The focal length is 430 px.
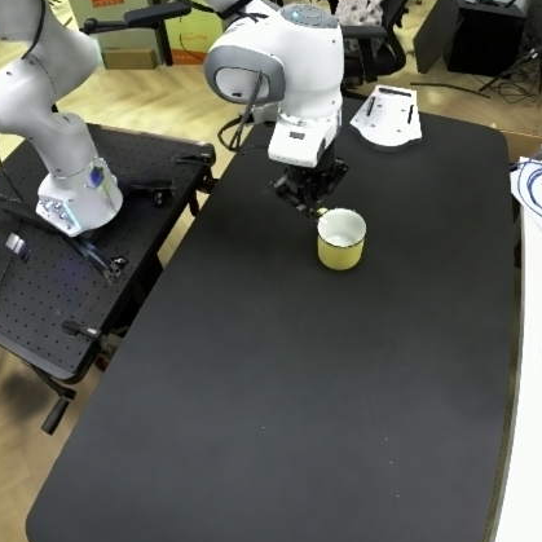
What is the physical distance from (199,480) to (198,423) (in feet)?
0.320

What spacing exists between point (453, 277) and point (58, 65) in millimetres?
832

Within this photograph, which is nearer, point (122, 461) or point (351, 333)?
point (122, 461)

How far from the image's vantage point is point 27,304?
0.818 m

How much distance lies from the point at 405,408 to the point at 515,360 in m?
1.028

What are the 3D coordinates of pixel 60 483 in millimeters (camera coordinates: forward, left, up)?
(623, 351, -374)

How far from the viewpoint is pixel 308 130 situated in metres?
0.533

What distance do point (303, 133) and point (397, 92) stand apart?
78.8 centimetres

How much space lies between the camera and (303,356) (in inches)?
29.39

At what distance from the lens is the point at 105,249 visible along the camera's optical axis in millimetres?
897

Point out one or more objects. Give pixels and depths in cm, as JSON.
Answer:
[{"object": "silver metal plate", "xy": [378, 135], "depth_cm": 103.8}, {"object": "yellow mug", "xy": [349, 233], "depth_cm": 85.9}]

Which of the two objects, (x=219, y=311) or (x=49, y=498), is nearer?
(x=49, y=498)

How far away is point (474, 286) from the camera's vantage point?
79.5 cm

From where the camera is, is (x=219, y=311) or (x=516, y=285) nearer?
(x=219, y=311)

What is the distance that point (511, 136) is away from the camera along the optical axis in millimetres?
1393

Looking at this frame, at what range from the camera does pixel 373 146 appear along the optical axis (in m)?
1.032

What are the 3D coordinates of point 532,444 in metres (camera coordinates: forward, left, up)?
(0.631, -0.450, -0.324)

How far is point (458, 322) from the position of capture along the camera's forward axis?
2.480 ft
